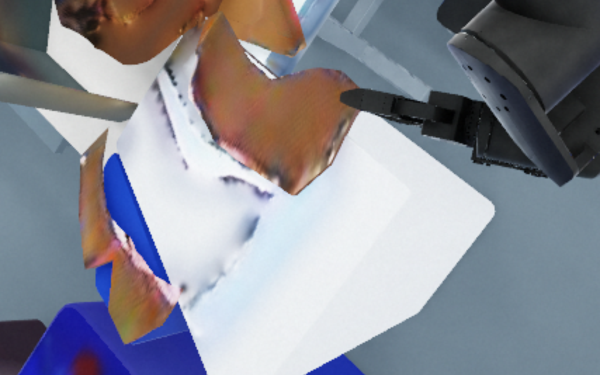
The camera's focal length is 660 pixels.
1. What's the depth of the white panel at (235, 290) in this frame?
95.6 centimeters.
2. Which is nearer in depth, the spot at (183, 264) or the spot at (534, 76)?
The spot at (534, 76).
3. What's the z-distance of the spot at (291, 304) from the camera?
91.3 centimeters.
4. Figure out whether the spot at (437, 254) or the spot at (108, 228) is nearer the camera.
The spot at (108, 228).
5. What's the depth of the spot at (332, 80) in this frame?
87.9 centimeters.
